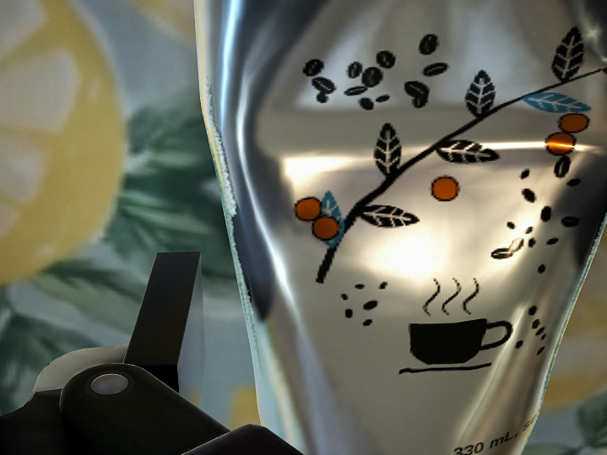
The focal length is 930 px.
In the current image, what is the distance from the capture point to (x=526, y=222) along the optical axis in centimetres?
13.4

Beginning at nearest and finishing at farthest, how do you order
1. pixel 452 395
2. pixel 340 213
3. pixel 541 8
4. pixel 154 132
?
pixel 541 8 < pixel 340 213 < pixel 452 395 < pixel 154 132

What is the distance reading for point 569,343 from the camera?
0.732ft

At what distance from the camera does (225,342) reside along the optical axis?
22.1 centimetres

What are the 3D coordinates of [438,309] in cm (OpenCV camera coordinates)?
(2.1, 1.3, 14.3)

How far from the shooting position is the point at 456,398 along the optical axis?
15.4 cm

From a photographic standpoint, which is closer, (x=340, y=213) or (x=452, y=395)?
(x=340, y=213)

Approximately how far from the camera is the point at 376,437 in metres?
0.159

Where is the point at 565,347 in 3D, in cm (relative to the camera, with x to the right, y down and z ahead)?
(6.3, 2.9, 22.4)

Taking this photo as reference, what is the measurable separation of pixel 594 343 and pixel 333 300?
0.349 ft

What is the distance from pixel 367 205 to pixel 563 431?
0.132m

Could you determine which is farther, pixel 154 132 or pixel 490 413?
pixel 154 132

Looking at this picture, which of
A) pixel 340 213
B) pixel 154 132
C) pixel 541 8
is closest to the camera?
pixel 541 8

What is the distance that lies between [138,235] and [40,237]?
0.021m

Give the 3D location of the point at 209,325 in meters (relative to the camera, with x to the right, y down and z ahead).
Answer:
(-0.022, 0.023, 0.219)

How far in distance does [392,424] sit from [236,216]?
4.8 centimetres

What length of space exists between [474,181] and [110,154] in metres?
0.091

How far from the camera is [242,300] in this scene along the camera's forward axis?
0.154 meters

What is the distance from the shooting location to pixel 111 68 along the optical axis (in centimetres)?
18.5

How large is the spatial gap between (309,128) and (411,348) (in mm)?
42

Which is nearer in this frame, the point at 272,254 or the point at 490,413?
the point at 272,254

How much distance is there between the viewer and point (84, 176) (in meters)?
0.197

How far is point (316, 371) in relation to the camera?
0.495 feet
